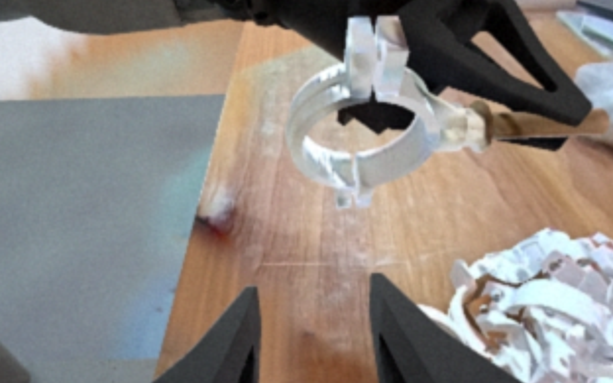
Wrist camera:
The white metal clamp at (439,124) is at a depth of 6 in.
Along the camera's viewing axis, the loose clamp at (558,362) is 9 in out.
Of the spot at (594,311) and the spot at (429,46), the one with the larger depth is the spot at (594,311).
Comparing how far the spot at (468,328) and the spot at (568,0) are from the camera, the farther is the spot at (568,0).
